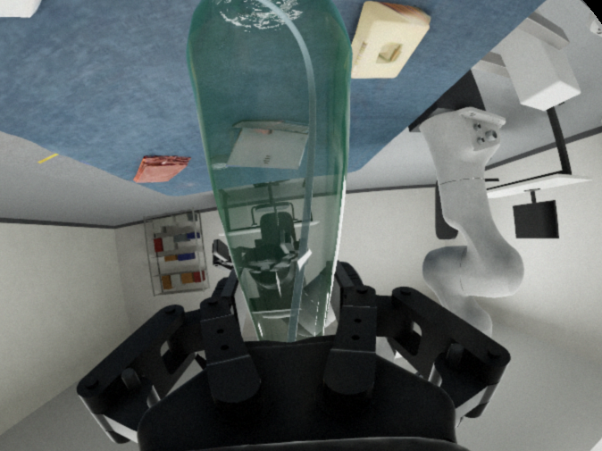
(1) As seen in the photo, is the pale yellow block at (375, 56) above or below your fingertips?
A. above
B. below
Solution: A
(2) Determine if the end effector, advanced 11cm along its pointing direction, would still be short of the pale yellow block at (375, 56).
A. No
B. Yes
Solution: B
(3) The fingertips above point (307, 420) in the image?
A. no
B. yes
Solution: B
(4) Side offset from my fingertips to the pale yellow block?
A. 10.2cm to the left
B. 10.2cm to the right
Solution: B
